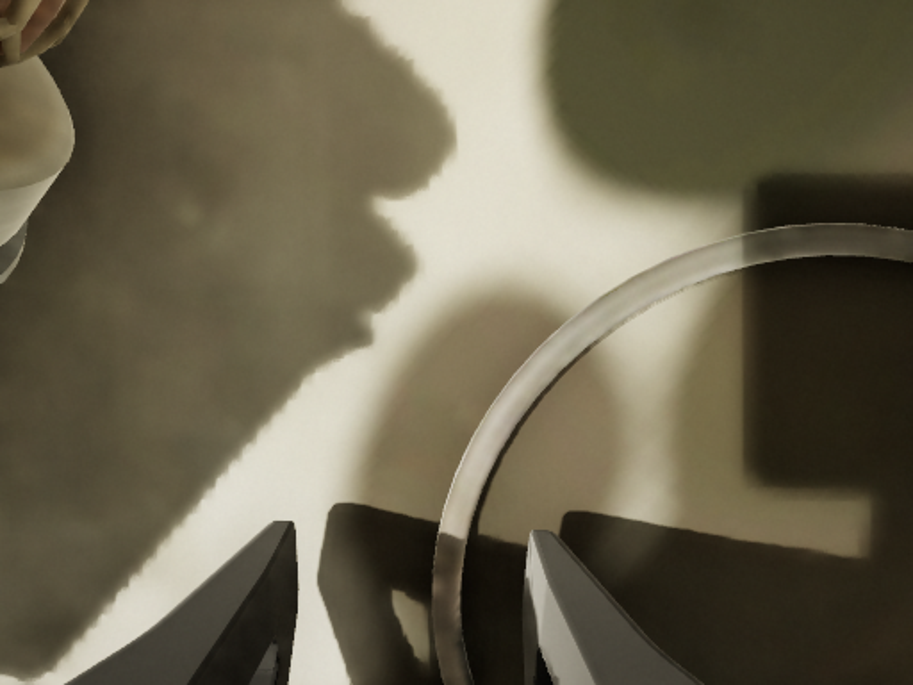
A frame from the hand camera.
alignment move for the thin ring?
(1) right 2.1 inches, down 1.5 inches (2) left 2.1 inches, up 1.5 inches (3) right 2.1 inches, up 1.5 inches (4) left 2.1 inches, down 1.5 inches
Answer: 3
How far must the end effector travel sideways and vertically to aim directly at the spot at pixel [553, 339]?
(1) right 0.7 inches, down 1.0 inches (2) right 0.7 inches, up 1.0 inches
Answer: 2
whats the distance to the spot at pixel [477, 493] from the gripper fingers
Answer: 0.5 inches.
Is the spot at pixel [906, 241] leftwards compared to the claw?
(1) No (2) Yes
Answer: 1
